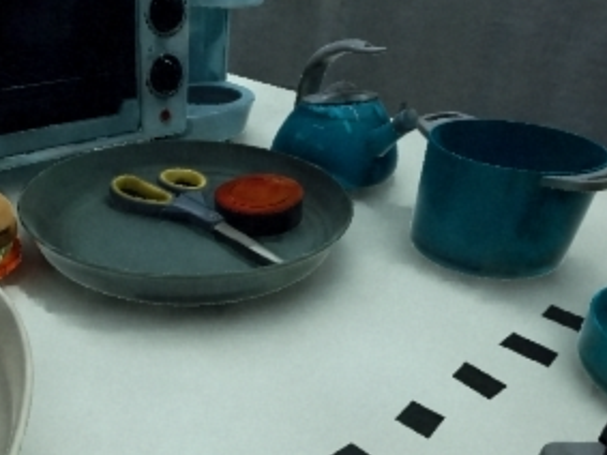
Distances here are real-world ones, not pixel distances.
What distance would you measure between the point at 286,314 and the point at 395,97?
0.832 meters

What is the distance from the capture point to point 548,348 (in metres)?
0.375

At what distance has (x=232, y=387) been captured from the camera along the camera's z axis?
0.304 meters

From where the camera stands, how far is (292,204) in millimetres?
455

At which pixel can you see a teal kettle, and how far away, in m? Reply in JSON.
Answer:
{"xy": [365, 129], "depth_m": 0.547}

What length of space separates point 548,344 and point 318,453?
0.174 meters

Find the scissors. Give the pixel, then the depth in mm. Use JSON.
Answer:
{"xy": [187, 209], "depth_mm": 459}

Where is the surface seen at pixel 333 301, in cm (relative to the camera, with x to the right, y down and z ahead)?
(1.6, 5.0, 39.4)

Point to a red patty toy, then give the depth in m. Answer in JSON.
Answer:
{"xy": [247, 200], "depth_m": 0.461}

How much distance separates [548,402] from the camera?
331 millimetres

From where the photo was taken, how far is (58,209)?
0.453 metres

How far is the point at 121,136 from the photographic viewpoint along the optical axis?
0.547 m

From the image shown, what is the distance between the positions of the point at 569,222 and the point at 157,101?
358mm

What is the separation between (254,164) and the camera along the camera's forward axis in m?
0.543

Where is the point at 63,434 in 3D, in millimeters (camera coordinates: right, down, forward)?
(-116, 101, 255)

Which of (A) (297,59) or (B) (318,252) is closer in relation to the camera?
(B) (318,252)

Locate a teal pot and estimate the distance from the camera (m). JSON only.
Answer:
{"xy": [507, 217], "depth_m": 0.419}

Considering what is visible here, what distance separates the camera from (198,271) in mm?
396

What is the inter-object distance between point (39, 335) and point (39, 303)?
0.036 metres

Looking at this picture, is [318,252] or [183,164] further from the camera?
[183,164]

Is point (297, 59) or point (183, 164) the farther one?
point (297, 59)
